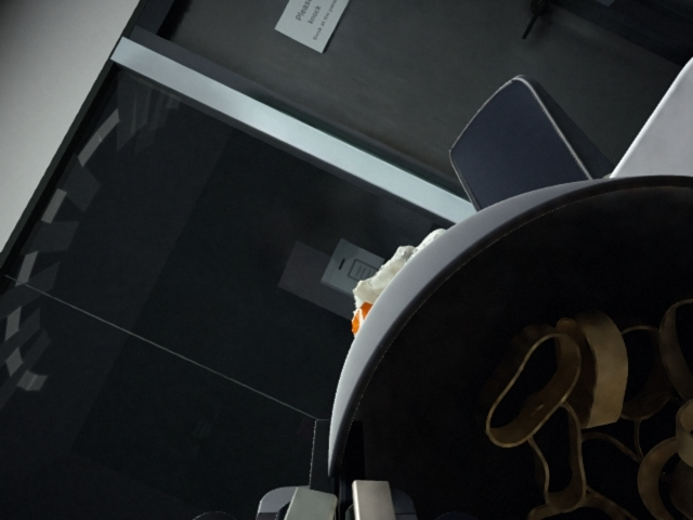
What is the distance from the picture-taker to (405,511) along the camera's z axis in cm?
14.4

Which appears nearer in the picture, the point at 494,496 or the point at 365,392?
the point at 365,392

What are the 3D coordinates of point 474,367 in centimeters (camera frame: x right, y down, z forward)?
(5.1, 4.2, 22.7)

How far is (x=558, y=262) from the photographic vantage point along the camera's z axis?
0.725 feet

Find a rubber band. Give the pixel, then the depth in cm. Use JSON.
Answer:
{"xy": [650, 475], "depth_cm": 20.8}

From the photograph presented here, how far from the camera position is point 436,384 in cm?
22.5

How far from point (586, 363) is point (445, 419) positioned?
0.059 metres

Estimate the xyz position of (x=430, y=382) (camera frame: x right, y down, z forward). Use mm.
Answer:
(33, 48, 225)

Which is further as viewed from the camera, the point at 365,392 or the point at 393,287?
the point at 365,392

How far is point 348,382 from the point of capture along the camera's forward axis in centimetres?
15.4

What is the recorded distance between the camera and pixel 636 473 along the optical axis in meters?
0.238

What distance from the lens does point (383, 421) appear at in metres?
0.221

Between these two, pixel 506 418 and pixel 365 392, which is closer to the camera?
pixel 365 392

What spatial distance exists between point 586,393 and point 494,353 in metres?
0.041

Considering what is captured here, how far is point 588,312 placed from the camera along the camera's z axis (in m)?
0.211

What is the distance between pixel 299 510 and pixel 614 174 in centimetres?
34.5

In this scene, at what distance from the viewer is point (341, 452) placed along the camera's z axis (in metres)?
0.149
